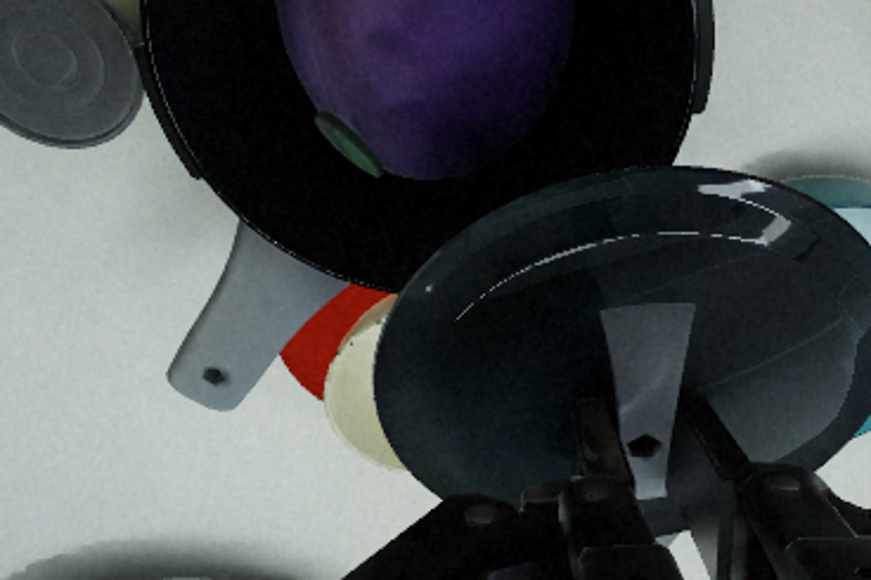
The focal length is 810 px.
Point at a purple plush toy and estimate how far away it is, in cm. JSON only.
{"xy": [453, 39], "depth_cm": 17.1}
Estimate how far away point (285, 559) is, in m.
0.395
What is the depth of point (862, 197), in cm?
25.8
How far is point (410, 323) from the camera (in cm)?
15.8
